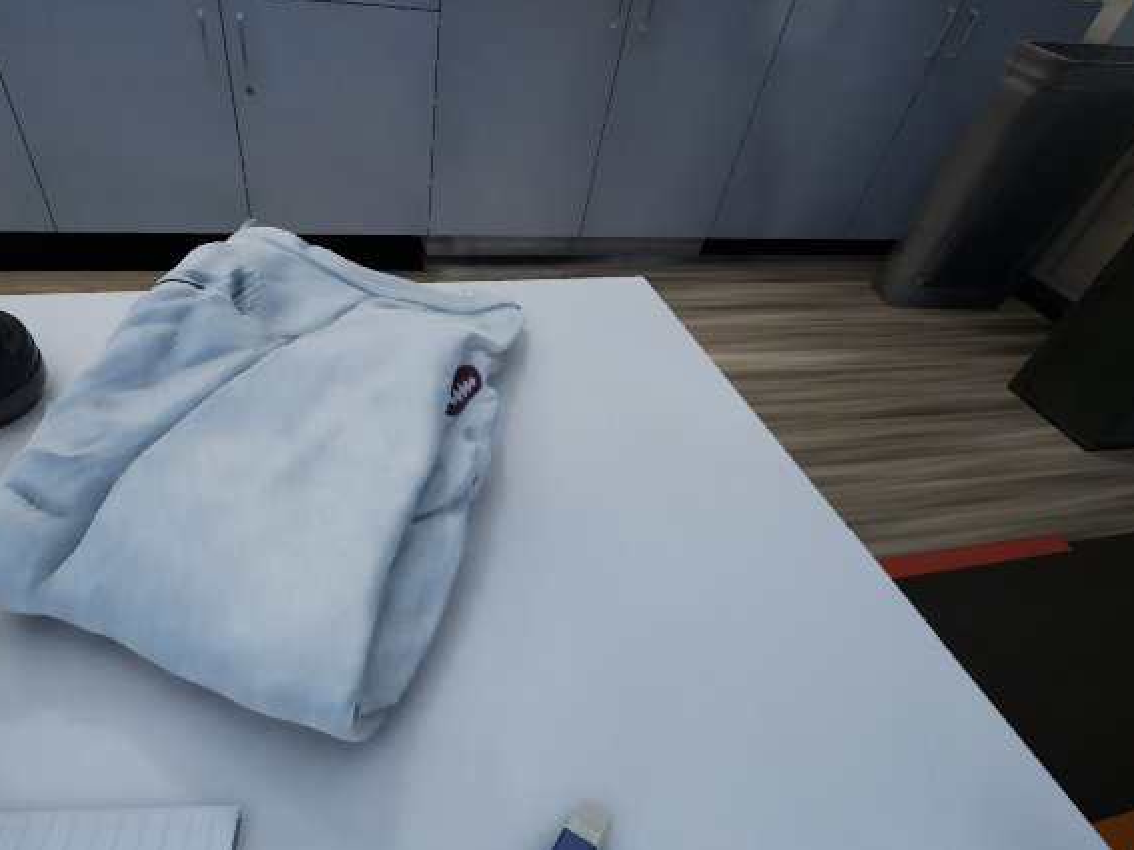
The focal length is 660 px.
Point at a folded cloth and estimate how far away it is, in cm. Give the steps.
Pixel: (175, 480)
Opposite edges: (70, 383), (466, 537)
Size in pixels = √((466 − 70)² + (537 − 383)²) = 425 px
Actual size ≈ 16.9 cm
Depth = focal length × actual size / size in pixels = 660 × 16.9 / 425 = 26.2 cm
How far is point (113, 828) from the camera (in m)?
0.214
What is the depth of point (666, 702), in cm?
27.1
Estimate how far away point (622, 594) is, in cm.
30.8
